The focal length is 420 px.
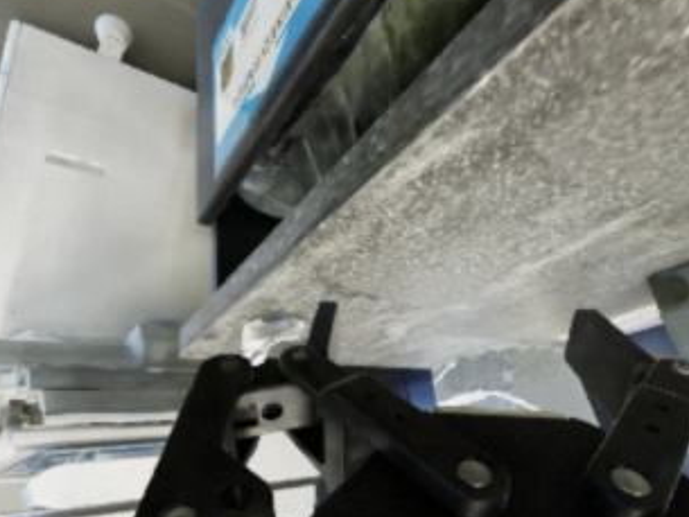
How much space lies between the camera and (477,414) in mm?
96

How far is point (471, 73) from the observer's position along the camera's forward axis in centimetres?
19.9

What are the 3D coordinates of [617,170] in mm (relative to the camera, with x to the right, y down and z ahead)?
(163, -49, 266)

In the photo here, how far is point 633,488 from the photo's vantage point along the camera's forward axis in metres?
0.067

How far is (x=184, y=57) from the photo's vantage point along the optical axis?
44.20 inches

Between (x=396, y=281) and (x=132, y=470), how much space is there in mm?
606

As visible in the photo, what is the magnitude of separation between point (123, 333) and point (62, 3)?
2.452ft

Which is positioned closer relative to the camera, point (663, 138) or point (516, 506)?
point (516, 506)

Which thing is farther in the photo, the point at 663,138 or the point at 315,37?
the point at 315,37

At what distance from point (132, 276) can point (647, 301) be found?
0.846 m

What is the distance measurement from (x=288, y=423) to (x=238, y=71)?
1.607 ft

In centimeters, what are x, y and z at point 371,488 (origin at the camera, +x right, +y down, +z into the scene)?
(0.5, 4.3, 7.4)

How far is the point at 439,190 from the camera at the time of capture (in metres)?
0.259

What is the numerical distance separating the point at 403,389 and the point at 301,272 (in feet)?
2.614

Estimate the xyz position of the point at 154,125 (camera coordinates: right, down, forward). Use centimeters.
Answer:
(-45.5, -30.2, 102.8)

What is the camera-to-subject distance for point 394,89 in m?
0.844

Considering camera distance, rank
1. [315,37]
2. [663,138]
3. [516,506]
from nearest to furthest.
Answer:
1. [516,506]
2. [663,138]
3. [315,37]

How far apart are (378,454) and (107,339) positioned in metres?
0.804

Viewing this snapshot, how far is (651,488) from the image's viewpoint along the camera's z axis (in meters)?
0.068

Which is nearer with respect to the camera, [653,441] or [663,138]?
[653,441]

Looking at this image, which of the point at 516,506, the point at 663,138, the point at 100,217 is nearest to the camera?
the point at 516,506

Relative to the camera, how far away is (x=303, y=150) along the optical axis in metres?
0.517

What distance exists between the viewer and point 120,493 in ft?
2.107
